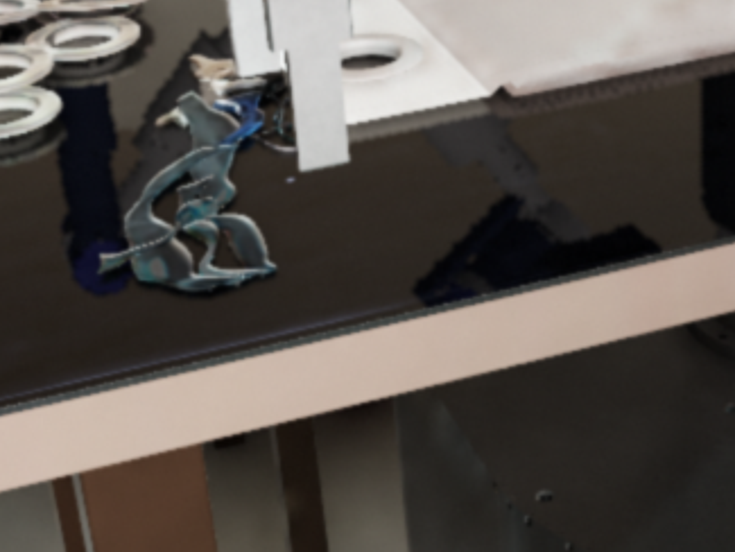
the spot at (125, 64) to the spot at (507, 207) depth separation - 199 millimetres.
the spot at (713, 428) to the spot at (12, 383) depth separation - 523 millimetres.
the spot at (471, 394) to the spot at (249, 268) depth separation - 525 millimetres.
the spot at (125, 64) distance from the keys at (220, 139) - 133 millimetres.
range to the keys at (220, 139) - 976 millimetres.
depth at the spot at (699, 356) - 1391 millimetres.
